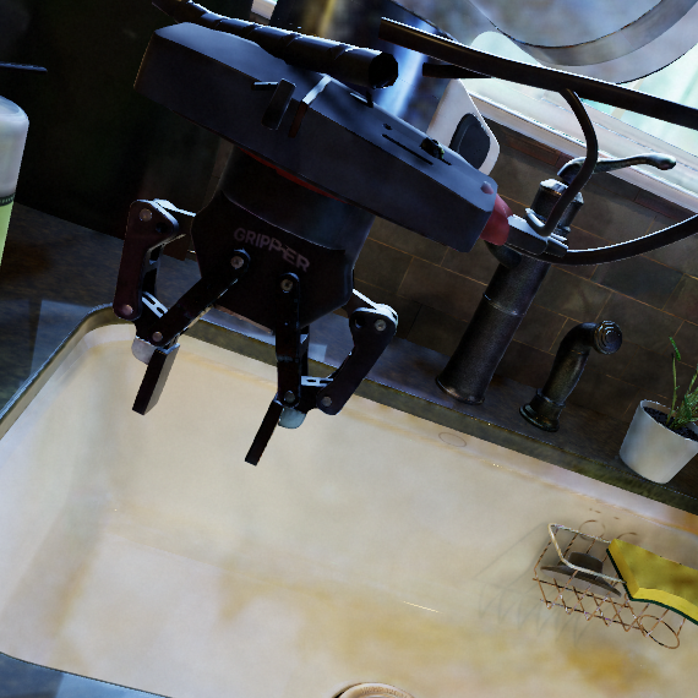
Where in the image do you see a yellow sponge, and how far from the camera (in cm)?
[663, 590], 70.0 cm

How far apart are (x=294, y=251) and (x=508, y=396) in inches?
20.72

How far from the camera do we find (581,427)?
0.83 metres

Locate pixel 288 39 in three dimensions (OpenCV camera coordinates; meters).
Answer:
(-0.021, -0.110, 0.269)

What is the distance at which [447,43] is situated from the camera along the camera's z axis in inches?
8.74

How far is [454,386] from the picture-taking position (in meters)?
0.76

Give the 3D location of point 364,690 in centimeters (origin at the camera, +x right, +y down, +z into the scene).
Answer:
(1.4, 31.7, 67.3)

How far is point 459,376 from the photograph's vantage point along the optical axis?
2.483ft

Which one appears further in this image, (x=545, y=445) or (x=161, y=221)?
(x=545, y=445)

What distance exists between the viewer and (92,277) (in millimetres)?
685

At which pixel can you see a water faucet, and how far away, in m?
[480,363], 0.748 m

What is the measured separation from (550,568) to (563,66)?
1.864 ft

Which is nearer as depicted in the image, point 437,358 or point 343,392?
point 343,392

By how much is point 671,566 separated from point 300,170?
2.180ft

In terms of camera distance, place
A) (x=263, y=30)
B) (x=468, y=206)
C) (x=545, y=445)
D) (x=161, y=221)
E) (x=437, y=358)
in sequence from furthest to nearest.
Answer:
1. (x=437, y=358)
2. (x=545, y=445)
3. (x=161, y=221)
4. (x=263, y=30)
5. (x=468, y=206)

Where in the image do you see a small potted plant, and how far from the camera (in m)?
(663, 432), 0.744 m

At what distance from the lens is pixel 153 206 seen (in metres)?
0.36

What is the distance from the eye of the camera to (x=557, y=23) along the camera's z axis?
0.824 ft

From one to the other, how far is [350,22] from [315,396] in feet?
0.57

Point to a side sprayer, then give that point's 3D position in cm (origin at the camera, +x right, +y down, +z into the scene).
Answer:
[561, 371], at (22.3, 2.4, 76.5)

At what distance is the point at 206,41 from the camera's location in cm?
26.8
